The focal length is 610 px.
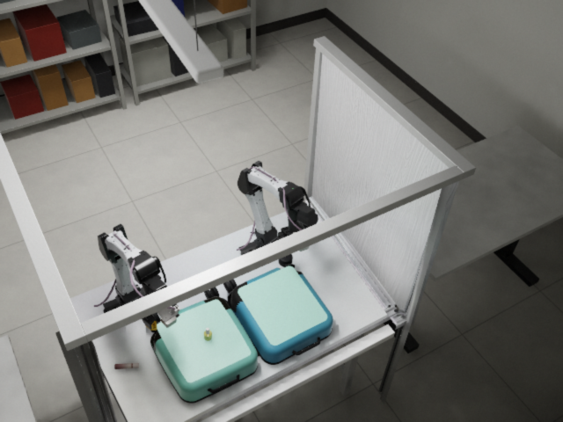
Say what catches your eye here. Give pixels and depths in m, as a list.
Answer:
- blue suitcase (273, 329): 2.317 m

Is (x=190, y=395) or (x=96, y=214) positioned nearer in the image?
(x=190, y=395)

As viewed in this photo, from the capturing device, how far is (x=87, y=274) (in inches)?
138.67

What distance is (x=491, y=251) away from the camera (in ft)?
9.06

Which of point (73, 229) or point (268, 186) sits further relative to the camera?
point (73, 229)

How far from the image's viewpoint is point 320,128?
2.64 m

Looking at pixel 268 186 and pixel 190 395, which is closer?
pixel 190 395

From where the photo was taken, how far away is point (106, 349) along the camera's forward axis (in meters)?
2.34

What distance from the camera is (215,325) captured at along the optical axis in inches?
90.91

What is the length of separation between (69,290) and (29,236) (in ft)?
6.29

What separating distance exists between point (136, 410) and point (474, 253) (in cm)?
157.5

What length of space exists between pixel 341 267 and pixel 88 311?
1.07 m

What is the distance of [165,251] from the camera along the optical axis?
3.66m

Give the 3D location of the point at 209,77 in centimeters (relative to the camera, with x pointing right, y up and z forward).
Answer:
(-15.5, 28.8, 132.0)

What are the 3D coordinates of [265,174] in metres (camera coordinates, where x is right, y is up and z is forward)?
(-0.063, 0.141, 2.358)

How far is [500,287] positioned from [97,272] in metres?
2.35

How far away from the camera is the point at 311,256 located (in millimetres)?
2693

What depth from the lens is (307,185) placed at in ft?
9.58
